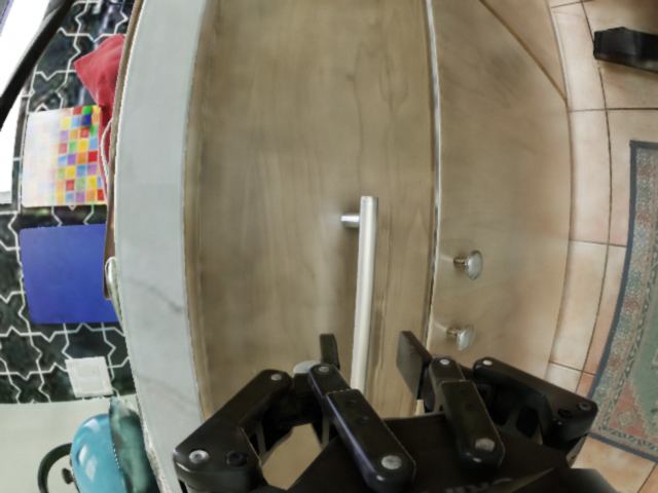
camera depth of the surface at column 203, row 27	16.0 centimeters
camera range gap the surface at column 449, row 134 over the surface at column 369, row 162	5.0 centimeters
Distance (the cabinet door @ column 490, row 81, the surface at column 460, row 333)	30.8 centimeters
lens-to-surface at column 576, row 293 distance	65.0 centimeters
